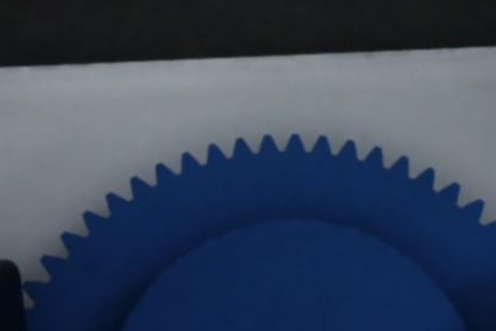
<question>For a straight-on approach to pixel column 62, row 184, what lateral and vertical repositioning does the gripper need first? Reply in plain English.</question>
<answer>2.6 cm to the left and 0.2 cm up to line up with pixel column 62, row 184.</answer>
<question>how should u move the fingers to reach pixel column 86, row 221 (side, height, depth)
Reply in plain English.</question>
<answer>To get to pixel column 86, row 221: 2.0 cm to the left, 0.3 cm up and 1.4 cm forward.</answer>
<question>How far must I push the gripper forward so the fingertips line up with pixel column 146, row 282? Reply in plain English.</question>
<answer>Around 0.9 cm forward.</answer>
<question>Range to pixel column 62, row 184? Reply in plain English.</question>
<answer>9.7 cm or so.</answer>
